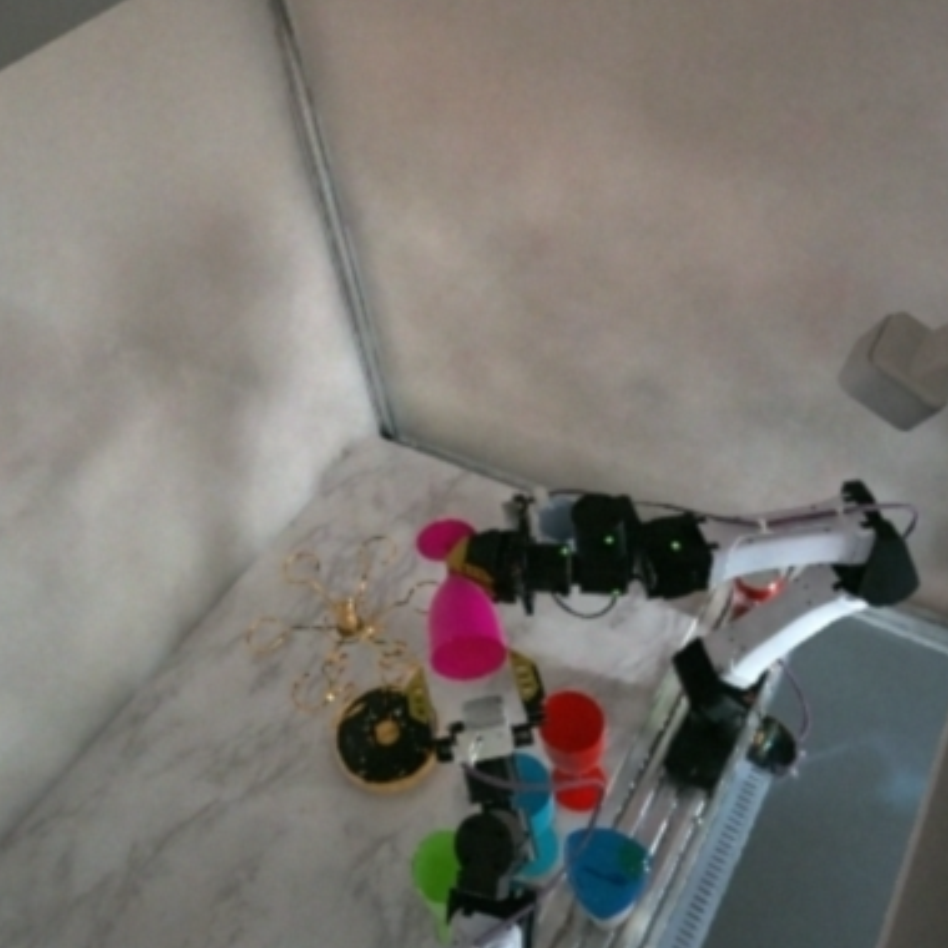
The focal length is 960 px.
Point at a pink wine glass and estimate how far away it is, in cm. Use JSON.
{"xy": [470, 622], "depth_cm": 101.7}
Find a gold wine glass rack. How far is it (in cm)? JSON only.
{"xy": [375, 752], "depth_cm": 137.0}
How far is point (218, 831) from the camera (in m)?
1.352
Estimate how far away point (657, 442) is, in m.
1.519
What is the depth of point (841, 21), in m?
0.969
